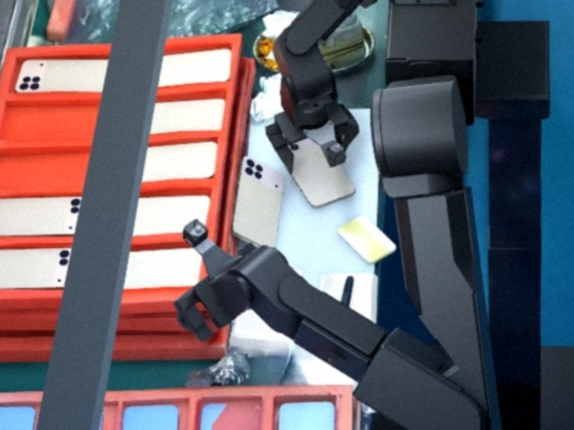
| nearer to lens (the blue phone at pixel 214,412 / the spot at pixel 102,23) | the blue phone at pixel 214,412 |
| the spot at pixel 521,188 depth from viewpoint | 3.02 metres |
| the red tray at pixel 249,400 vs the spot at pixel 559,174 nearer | the red tray at pixel 249,400 |
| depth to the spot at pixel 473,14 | 2.83 metres |
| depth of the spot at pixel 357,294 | 3.30 metres |
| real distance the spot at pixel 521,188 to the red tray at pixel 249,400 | 0.49 metres |
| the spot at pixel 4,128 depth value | 3.47 metres |
